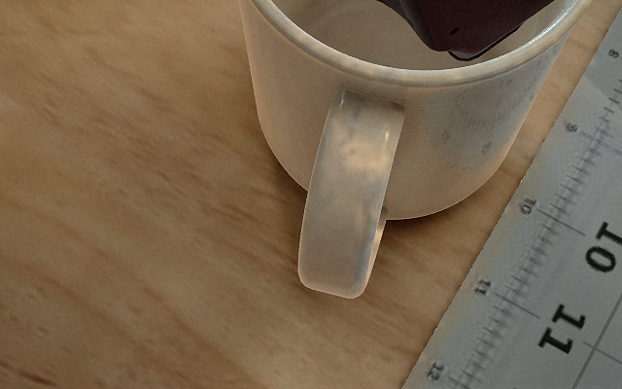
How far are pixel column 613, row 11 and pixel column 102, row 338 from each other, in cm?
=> 16.5
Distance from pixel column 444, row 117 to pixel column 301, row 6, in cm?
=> 9.3
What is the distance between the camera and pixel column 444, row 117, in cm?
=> 29.2
